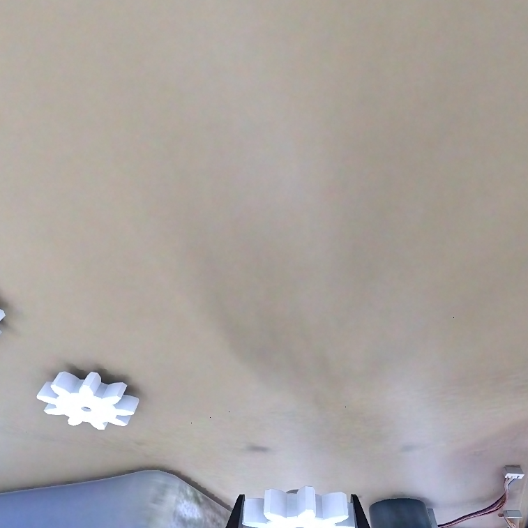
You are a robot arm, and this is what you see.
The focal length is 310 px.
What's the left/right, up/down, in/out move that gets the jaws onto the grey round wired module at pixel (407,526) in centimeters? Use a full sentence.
The arm brings its fingertips to the grey round wired module at pixel (407,526) by translating the gripper 6.3 centimeters to the right, 10.8 centimeters down and 5.5 centimeters forward.

